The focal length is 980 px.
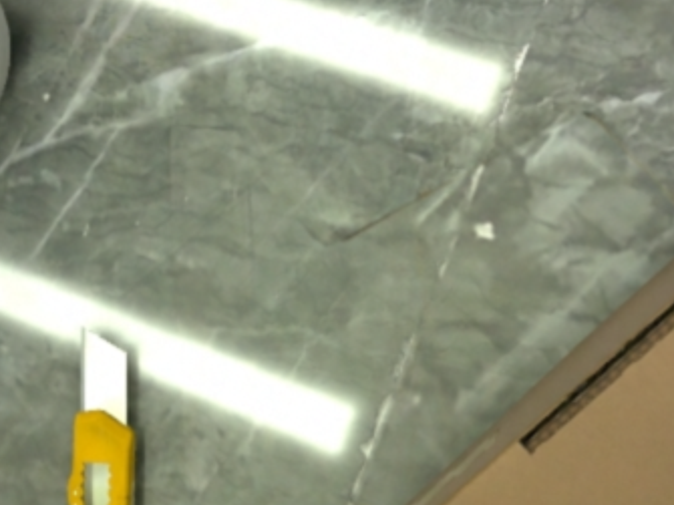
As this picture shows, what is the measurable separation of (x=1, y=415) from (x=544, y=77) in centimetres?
23.2

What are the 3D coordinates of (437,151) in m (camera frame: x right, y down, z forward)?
(0.033, -0.033, 0.325)

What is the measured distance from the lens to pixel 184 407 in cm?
35.0

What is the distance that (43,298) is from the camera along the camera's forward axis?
36.0 cm

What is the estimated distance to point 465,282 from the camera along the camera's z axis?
325mm

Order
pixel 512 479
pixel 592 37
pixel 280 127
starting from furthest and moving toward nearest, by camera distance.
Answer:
pixel 280 127, pixel 592 37, pixel 512 479

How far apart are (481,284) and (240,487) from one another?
0.369 ft

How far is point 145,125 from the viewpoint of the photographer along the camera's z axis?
34.8cm

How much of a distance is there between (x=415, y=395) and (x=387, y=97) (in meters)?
0.101

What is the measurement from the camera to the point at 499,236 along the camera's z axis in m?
0.322

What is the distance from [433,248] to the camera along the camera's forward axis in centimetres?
32.7

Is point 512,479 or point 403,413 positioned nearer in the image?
point 512,479

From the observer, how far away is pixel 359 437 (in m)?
0.336

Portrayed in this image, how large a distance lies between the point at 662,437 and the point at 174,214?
7.15 inches

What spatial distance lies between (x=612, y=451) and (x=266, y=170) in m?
0.151

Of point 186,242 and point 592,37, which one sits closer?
point 592,37

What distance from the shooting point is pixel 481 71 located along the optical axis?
32.1 cm

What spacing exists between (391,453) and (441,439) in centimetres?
1.8

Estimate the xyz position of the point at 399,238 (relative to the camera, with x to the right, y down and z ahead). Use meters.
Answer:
(0.021, -0.005, 0.329)

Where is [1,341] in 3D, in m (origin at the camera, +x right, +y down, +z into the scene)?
(-0.126, 0.033, 0.365)

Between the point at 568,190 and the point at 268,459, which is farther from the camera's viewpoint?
the point at 268,459

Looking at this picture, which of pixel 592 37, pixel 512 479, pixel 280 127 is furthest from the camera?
pixel 280 127

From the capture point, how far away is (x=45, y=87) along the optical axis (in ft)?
1.169
